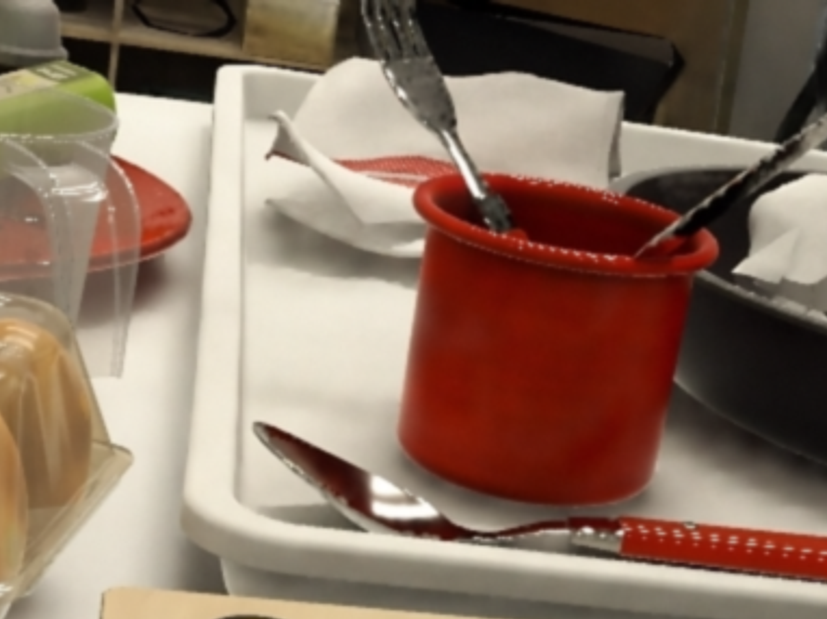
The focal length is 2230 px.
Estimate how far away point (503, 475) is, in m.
0.650
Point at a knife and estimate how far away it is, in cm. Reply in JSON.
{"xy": [685, 224], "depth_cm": 61.6}
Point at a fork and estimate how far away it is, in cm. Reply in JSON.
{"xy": [418, 100], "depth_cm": 69.0}
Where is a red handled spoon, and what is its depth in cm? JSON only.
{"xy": [405, 514], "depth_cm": 62.4}
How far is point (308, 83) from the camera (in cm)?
111.6
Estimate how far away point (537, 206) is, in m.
0.701
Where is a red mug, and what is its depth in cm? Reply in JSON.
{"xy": [592, 364], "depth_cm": 64.0}
